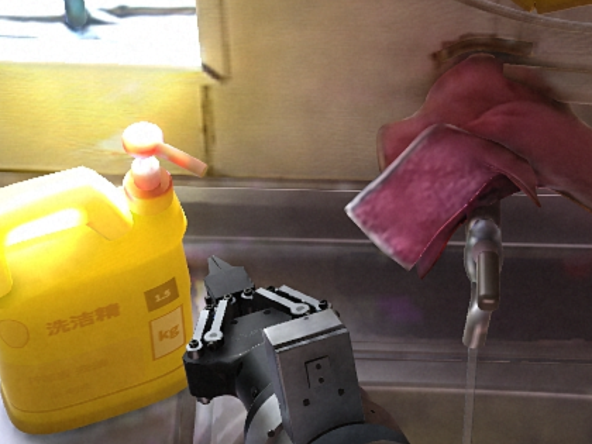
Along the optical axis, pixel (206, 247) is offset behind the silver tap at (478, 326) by 0.25 metres.
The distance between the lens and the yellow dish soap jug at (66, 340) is 1.54 metres.
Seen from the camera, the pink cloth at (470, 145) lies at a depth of 1.48 metres.
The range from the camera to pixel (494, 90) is 1.52 metres.
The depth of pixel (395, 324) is 1.67 metres.
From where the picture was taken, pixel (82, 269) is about 1.50 metres away.
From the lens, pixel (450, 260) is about 1.71 metres away.
